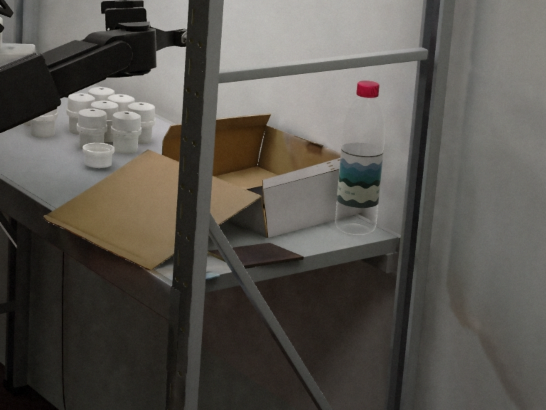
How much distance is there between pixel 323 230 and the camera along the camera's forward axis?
2458 mm

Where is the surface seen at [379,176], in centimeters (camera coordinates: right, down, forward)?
(15.6, -4.2, 242.6)

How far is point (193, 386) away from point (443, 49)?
1.896ft

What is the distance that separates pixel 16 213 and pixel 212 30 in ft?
2.036

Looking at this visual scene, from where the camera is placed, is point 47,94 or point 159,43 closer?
point 47,94

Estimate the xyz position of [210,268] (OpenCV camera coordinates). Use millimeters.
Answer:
(-87, 88, 2284)

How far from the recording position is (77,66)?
242.6 centimetres

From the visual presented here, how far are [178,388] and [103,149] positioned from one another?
569 millimetres

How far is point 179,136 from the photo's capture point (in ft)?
8.446

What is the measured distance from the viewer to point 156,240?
2319mm

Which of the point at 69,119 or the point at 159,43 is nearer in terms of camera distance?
the point at 159,43

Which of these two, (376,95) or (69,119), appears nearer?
(376,95)

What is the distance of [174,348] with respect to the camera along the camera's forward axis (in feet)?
7.327

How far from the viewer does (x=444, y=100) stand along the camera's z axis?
7.652 feet

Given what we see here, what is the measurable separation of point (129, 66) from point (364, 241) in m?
0.443

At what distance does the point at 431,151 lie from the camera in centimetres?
234.8

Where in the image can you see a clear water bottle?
(370, 151)

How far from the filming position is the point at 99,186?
2474 mm
